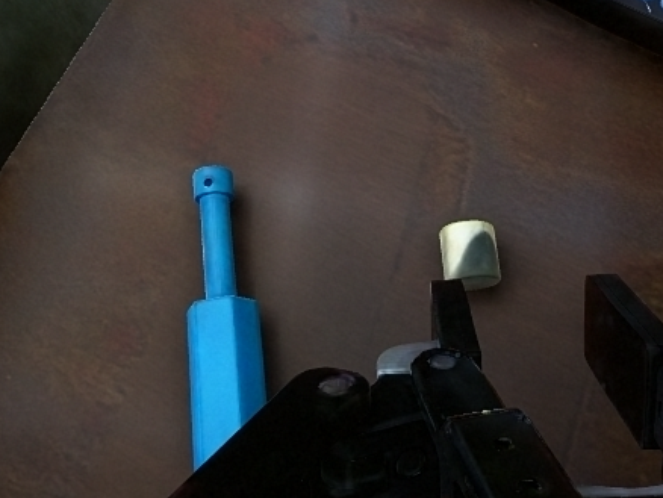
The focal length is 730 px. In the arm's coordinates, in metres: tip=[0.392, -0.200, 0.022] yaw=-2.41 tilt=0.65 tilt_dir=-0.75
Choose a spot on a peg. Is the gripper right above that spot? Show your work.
Peg: at (468, 261)
Going straight down, the gripper lands at: (499, 365)
Offset right in the picture ≈ -0.009 m
Offset up in the picture ≈ 0.031 m
Picture right, in the arm's axes = (cos(yaw), sin(yaw)) = (cos(-2.41), sin(-2.41)) = (-0.744, -0.668)
Picture up, in the arm's axes = (-sin(yaw), cos(yaw)) = (0.668, -0.744)
Move = offset right * picture right + offset up * picture up = -0.009 * (-0.744, -0.668) + 0.031 * (0.668, -0.744) = (0.027, -0.017) m
Target = tip + move = (0.392, -0.200) + (0.027, -0.017) = (0.419, -0.217) m
Length of the move = sqrt(0.027^2 + (-0.017)^2) = 0.032 m
Lined up (within 0.02 m)? 0.032 >= 0.02, so no
